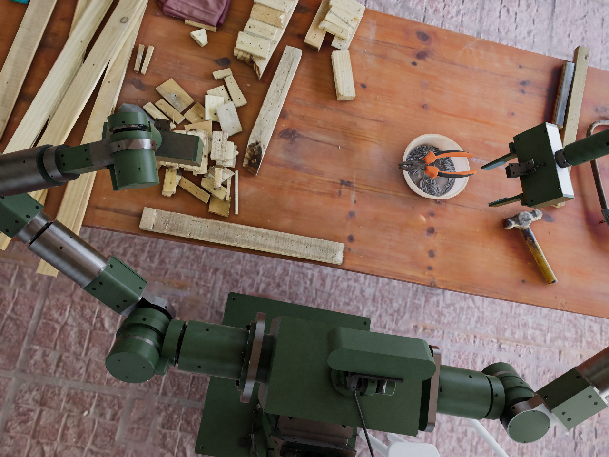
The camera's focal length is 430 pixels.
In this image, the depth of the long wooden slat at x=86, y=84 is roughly 998 mm.
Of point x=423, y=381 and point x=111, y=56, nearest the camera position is point x=423, y=381.
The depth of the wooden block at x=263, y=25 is 1116 mm.
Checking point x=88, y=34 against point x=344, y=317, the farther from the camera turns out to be point x=344, y=317.
